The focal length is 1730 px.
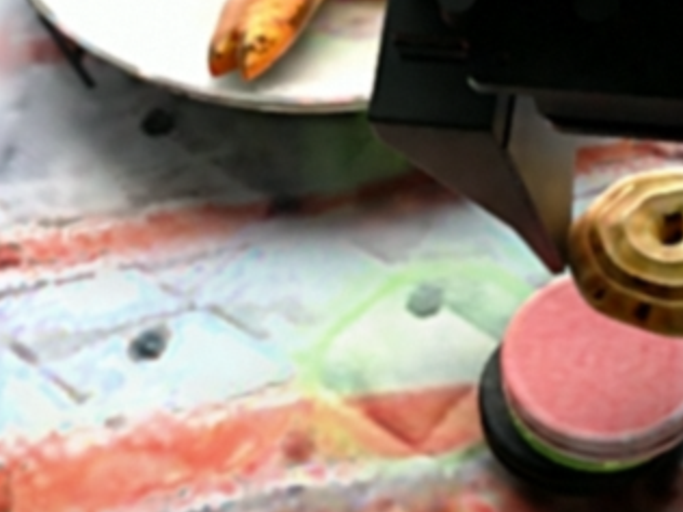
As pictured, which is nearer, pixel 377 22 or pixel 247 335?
pixel 247 335

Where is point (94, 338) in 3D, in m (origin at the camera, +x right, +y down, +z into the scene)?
(-0.058, 0.019, 0.410)

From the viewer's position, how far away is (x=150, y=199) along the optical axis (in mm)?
434

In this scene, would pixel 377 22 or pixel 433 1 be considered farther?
pixel 377 22

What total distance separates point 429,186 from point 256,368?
0.07 metres

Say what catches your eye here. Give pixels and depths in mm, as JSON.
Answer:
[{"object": "dark round disc", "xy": [558, 478], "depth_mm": 362}, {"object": "golden brown round pastry", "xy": [619, 256], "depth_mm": 329}]

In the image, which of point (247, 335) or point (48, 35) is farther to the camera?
point (48, 35)

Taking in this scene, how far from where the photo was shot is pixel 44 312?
417 mm

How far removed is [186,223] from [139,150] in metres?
0.03

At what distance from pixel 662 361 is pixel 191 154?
0.469 ft

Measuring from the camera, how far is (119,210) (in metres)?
0.43

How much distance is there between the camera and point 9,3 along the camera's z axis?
484 mm

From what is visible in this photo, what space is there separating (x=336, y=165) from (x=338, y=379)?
6.4 centimetres

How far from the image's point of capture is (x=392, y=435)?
1.258 feet

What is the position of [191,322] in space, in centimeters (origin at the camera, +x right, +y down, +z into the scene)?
(-3.5, 1.6, 40.9)

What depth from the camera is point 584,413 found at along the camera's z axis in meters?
0.35

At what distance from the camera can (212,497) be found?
14.94 inches

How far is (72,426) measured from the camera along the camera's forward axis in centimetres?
39.6
